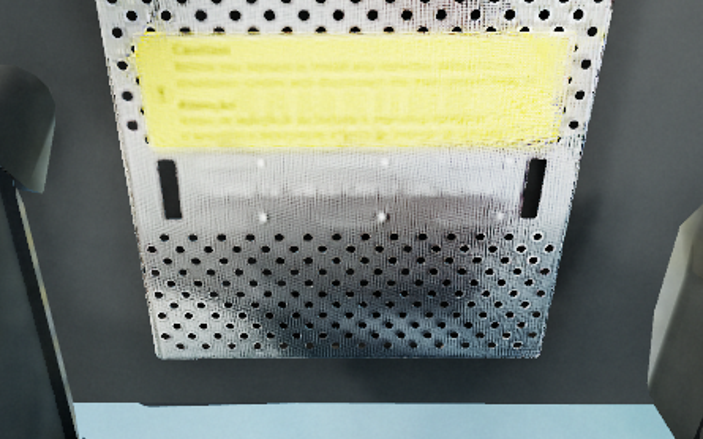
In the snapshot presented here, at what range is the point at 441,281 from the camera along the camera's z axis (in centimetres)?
12.5

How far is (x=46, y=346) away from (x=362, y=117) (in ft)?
0.19

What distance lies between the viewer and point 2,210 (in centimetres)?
7.1

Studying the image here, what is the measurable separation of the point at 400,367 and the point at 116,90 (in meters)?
0.08

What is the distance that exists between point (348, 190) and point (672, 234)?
63 mm

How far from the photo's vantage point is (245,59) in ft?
0.33

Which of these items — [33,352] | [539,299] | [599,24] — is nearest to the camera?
[33,352]

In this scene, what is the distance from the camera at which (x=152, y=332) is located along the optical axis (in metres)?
0.13

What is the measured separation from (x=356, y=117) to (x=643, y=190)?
0.181 feet

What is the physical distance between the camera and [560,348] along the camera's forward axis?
0.14m

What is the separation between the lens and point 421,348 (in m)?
0.13

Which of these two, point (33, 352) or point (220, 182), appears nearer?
point (33, 352)

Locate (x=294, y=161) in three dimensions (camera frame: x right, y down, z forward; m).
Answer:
(-0.010, -0.010, 0.110)

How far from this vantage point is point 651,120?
11.3cm

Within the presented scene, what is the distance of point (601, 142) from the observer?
0.377 feet

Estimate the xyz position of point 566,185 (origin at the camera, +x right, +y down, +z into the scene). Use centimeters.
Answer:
(3.7, -0.6, 11.5)

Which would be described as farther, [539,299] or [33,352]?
[539,299]
